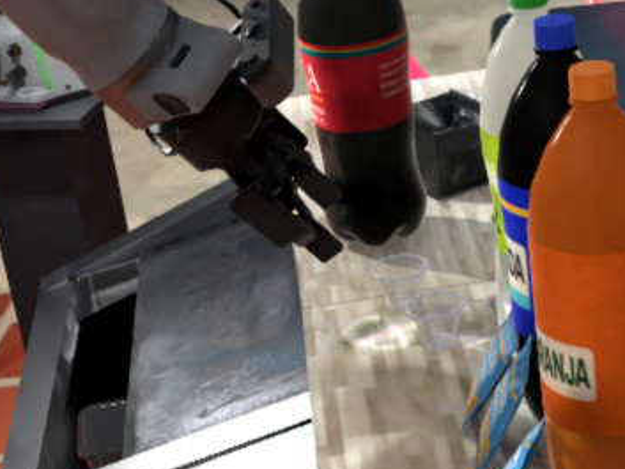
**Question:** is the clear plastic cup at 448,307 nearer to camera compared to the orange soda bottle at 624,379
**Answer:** No.

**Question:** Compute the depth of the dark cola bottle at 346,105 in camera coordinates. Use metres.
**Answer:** 1.58 m.

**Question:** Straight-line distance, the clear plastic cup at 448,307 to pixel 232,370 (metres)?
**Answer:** 0.35 m.

